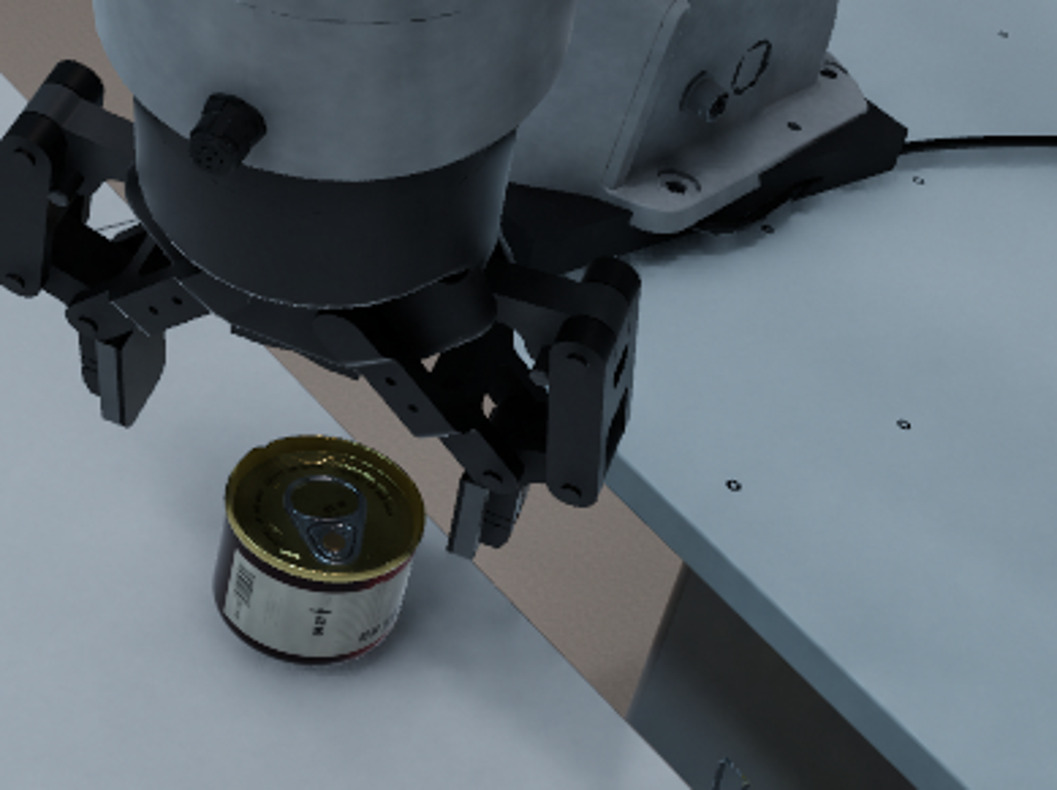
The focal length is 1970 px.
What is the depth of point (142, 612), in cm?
52.2
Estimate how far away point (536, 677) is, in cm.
53.5
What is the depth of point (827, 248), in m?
0.758
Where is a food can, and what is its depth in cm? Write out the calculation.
Pixel: (300, 587)
Opposite edges: (286, 662), (342, 439)
Size in pixels = sqrt((342 - 286)^2 + (662 - 439)^2) = 230 px
True size: about 6.2 cm
Depth = focal length * true size / size in pixels = 1970 * 6.2 / 230 = 53.1 cm
